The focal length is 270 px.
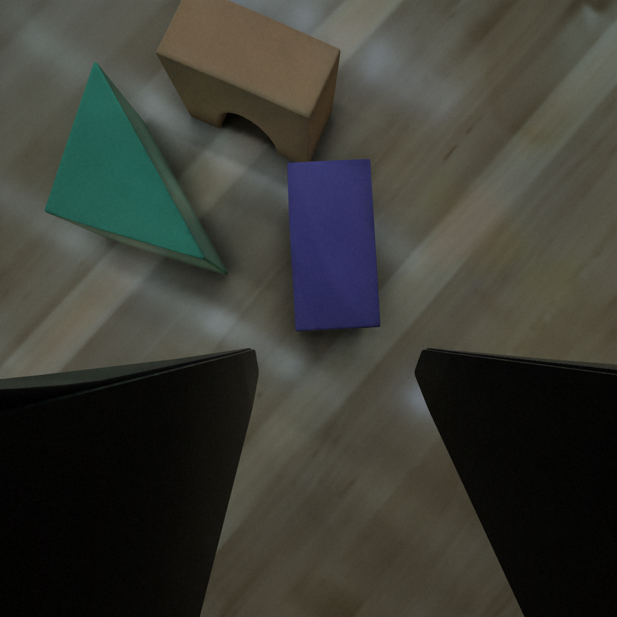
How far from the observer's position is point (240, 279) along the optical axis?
15.4cm

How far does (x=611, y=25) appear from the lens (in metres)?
0.165

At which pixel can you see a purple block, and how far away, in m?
(314, 205), 0.119 m

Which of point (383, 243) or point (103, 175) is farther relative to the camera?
point (383, 243)

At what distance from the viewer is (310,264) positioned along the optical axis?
11.7 cm

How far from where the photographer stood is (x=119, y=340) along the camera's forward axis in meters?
0.152

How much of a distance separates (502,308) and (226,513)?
0.633 feet

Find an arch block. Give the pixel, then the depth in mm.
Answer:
[234,55], 122 mm

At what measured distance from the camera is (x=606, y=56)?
164 mm

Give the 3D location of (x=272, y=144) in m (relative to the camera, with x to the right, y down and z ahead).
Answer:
(-0.021, -0.096, 0.159)

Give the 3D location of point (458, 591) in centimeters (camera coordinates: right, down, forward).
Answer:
(8.2, 15.5, 14.7)

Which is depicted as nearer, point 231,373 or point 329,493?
point 231,373

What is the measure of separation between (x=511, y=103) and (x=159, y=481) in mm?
239

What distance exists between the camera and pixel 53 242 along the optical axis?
15.4 centimetres

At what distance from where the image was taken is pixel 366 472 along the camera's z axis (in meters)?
0.150

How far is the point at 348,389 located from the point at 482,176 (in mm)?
148

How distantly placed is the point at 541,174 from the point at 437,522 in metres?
0.209

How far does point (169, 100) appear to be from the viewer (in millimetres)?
159

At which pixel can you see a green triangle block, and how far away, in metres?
[102, 152], 0.120 metres

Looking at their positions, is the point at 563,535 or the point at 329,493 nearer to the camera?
the point at 563,535
